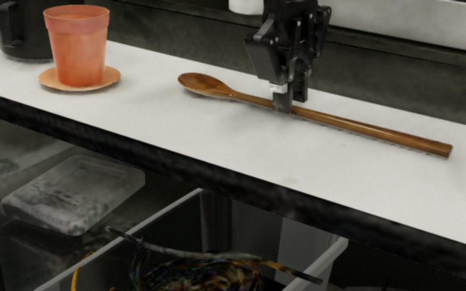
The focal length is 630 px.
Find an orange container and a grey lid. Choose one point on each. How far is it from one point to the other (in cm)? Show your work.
Orange container: at (66, 25), depth: about 71.6 cm
Grey lid: at (82, 193), depth: about 97.3 cm
Offset across the image: about 21.4 cm
Depth offset = 97.3 - 71.6 = 25.7 cm
Total distance = sqrt(offset across the image^2 + depth offset^2) = sqrt(21.4^2 + 25.7^2) = 33.4 cm
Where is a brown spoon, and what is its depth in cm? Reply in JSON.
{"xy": [435, 149], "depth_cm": 61.1}
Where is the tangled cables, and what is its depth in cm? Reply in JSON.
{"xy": [215, 264], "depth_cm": 89.9}
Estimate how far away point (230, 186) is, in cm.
58.1
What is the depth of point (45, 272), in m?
0.884
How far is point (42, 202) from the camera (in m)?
0.944
